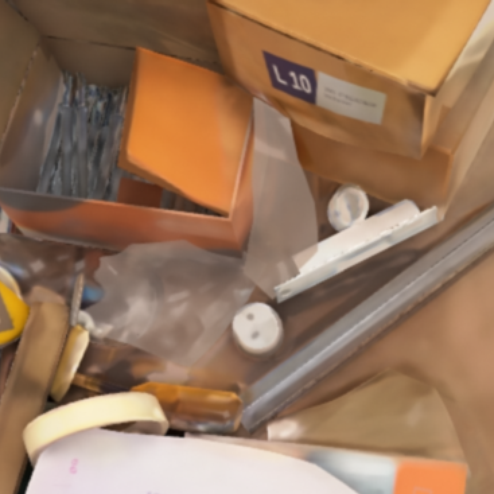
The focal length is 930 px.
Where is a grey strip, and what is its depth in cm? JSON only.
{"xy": [450, 260], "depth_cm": 65.6}
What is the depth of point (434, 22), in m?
0.548
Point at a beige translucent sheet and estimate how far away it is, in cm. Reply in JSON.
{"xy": [400, 411], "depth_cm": 58.9}
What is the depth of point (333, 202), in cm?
66.9
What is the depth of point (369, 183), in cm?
66.6
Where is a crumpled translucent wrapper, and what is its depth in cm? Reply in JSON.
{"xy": [170, 288], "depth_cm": 64.3}
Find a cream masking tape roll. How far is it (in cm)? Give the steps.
Pixel: (108, 409)
Endpoints: (24, 442), (161, 408)
Size in pixels = √((161 − 24)² + (442 − 408)²) = 141 px
Actual size ≈ 8.2 cm
Distance from the camera = focal length × actual size ÷ size in pixels = 930 × 8.2 ÷ 141 = 54.1 cm
